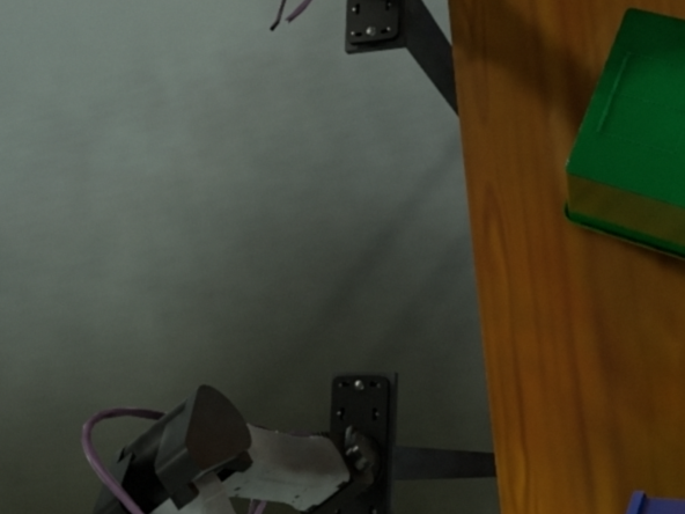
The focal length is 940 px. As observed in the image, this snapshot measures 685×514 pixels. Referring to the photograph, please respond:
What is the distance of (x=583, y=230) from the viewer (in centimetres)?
105.0

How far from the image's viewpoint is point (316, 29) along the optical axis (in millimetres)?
2311

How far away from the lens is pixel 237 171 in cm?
230.6

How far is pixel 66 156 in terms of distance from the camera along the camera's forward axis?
2507 millimetres

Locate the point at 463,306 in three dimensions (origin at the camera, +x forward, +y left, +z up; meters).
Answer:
(2.023, -0.263, -0.107)

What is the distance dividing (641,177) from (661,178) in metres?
0.018

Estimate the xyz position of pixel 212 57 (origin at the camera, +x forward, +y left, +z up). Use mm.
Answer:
(2406, 325, 501)

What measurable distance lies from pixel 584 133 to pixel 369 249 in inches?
48.27

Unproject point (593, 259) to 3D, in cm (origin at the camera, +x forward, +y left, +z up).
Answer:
(103.9, -28.1, -0.3)

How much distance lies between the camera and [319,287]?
7.081ft

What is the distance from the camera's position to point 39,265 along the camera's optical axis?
246.2 cm

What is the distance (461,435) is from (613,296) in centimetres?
100.0

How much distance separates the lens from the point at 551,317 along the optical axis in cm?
104.2

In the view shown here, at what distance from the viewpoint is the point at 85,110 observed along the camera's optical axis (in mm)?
2518

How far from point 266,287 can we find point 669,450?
1.354 m

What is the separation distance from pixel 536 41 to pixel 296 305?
1162 millimetres

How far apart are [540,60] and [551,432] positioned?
17.23 inches

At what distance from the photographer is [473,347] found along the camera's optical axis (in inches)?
78.51
